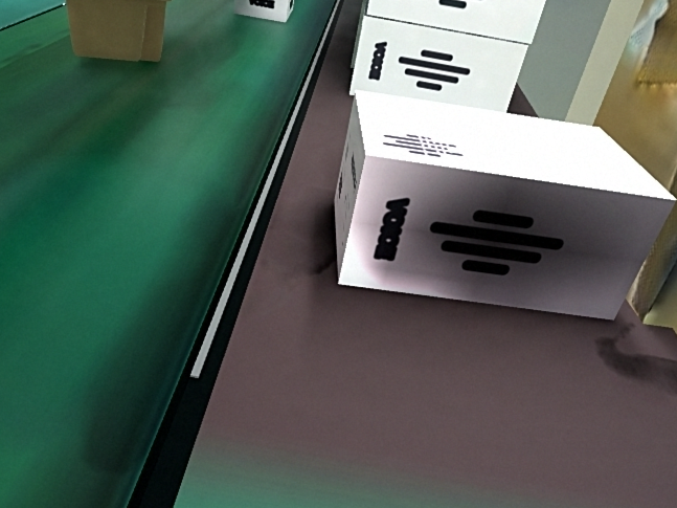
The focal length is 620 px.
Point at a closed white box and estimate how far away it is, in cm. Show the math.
Pixel: (604, 219)
Endpoints: (336, 185), (658, 234)
Size in the image = √((658 - 336)² + (234 - 185)²) = 326 px
Real size ≈ 24.4 cm
Depth = focal length × real size / size in the image = 620 × 24.4 / 326 = 46.4 cm
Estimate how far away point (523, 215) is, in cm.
44.9
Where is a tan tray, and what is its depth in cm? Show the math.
Pixel: (129, 9)
Endpoints: (66, 5), (165, 17)
Size in the image = √((165 - 66)² + (17 - 5)²) = 100 px
Real size ≈ 13.5 cm
Depth = focal length × real size / size in the image = 620 × 13.5 / 100 = 83.7 cm
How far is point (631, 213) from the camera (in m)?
0.45
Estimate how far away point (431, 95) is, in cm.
88.5
